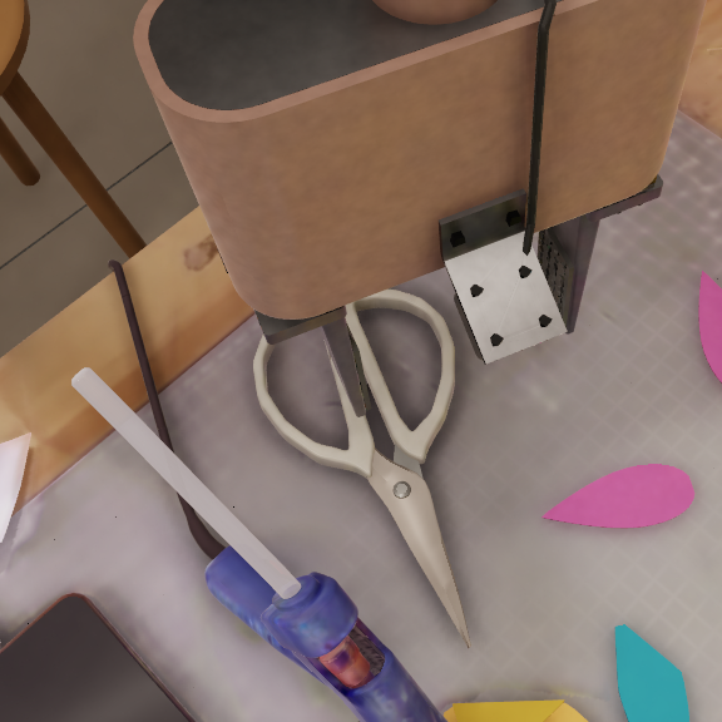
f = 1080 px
estimated width of the pink petal located at (x=644, y=499): 0.024 meters.
object length the pink petal located at (x=644, y=499): 0.064 meters.
camera depth of the pink petal located at (x=644, y=499): 0.448 meters.
the pink petal located at (x=644, y=499)–the white scissors located at (x=408, y=485) distance: 0.098 meters.
the white scissors camera distance: 0.445 meters.
